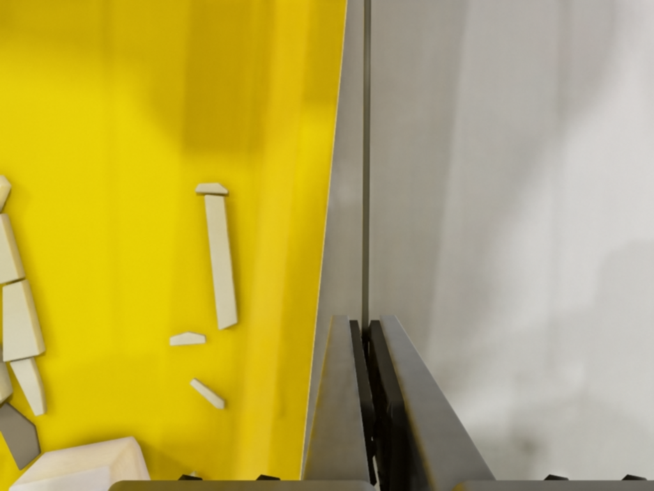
- the foam shaving located at <209, 394> side-to-side offset from the gripper axis: 5.0 centimeters left
- the foam strip located at <18, 319> lateral position vs fingertips: 11.3 centimeters left
- forward reach from the jaw tips to the foam strip located at <18, 319>: 5.6 centimeters
- forward distance from the gripper tips along the gripper's axis to the foam shaving located at <209, 394>: 5.7 centimeters
